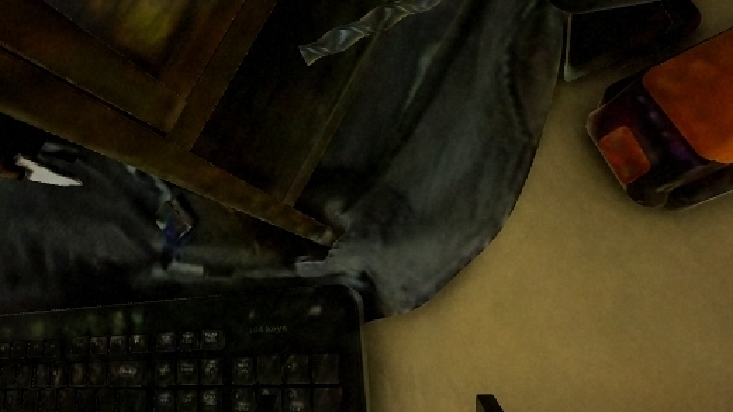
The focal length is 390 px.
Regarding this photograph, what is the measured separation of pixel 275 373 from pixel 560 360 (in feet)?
0.552

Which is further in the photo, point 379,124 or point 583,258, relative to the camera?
point 379,124

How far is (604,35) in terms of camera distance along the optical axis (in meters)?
0.246

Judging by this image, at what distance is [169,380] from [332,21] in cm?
25.4

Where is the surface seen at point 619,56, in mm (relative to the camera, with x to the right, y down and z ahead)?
(159, -94, 252)

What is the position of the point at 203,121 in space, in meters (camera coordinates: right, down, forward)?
(-0.056, -0.029, 0.133)

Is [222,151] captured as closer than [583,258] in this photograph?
Yes

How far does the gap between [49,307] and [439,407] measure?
0.346 meters

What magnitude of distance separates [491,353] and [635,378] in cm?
7.2

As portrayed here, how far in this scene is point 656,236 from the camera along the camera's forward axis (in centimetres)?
22.9

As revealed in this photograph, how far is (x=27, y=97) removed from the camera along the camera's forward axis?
0.284 feet

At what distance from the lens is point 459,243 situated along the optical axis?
0.824 ft

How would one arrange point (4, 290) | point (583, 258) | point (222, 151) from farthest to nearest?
point (4, 290) → point (583, 258) → point (222, 151)

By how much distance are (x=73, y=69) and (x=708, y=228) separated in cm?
29.3

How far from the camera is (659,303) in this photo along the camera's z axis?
8.68 inches

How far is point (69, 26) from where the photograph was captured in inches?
3.46

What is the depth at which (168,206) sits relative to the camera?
0.983ft

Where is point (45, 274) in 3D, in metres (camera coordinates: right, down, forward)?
(-0.285, 0.061, 0.337)

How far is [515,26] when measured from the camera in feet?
0.838

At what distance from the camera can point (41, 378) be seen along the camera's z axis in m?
0.295

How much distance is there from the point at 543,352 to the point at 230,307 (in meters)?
0.198

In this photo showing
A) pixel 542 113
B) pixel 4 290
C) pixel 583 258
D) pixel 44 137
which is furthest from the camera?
pixel 4 290
